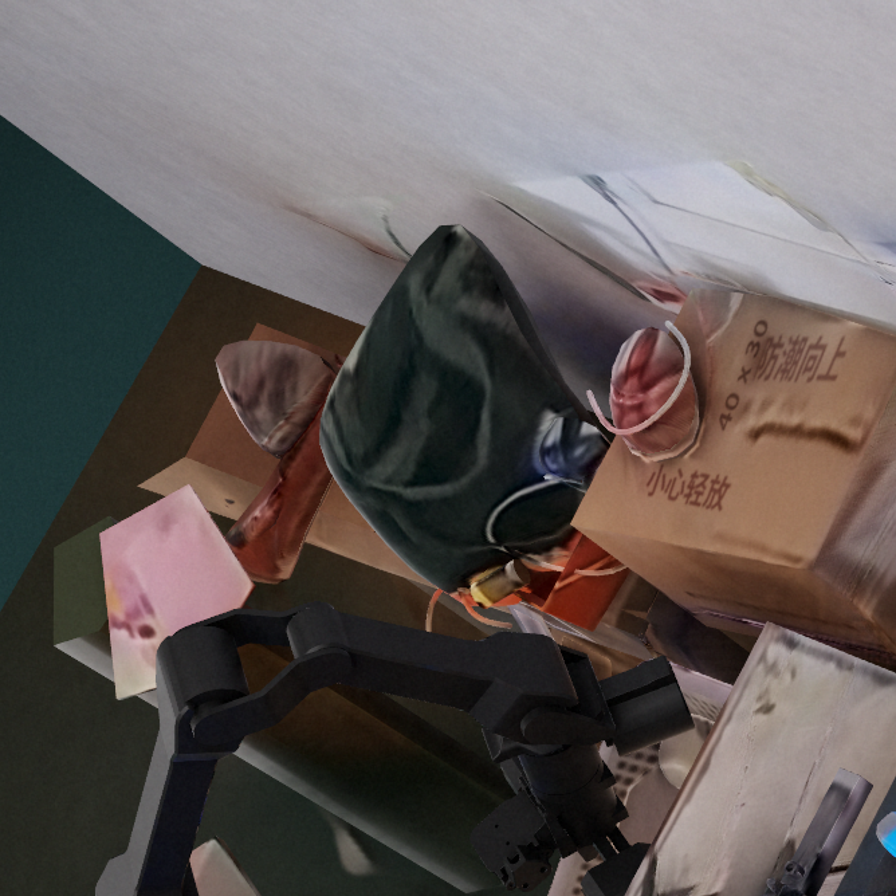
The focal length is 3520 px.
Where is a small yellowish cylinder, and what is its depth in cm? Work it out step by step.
Location: (513, 577)
Endpoints: (475, 599), (527, 568)
Apparent size = √((527 − 475)² + (599 − 568)²) = 61 px
Actual size ≈ 5.0 cm
Distance from the camera = focal length × actual size ÷ apparent size = 3520 × 5.0 ÷ 61 = 288.5 cm
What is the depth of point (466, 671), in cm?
249.8
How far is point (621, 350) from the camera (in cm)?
280.5
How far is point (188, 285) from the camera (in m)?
4.217
